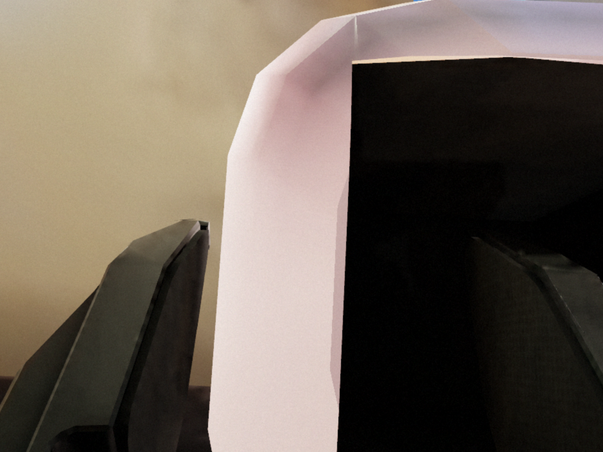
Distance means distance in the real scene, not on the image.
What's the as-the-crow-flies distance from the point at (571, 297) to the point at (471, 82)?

around 3.9 centimeters

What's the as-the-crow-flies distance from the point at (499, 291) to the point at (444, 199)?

around 9.2 centimeters

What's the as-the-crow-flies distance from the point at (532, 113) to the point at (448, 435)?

around 10.7 centimeters

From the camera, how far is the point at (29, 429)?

around 6.4 centimeters

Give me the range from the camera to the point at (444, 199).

around 17.9 centimeters

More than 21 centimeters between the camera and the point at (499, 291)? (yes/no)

no

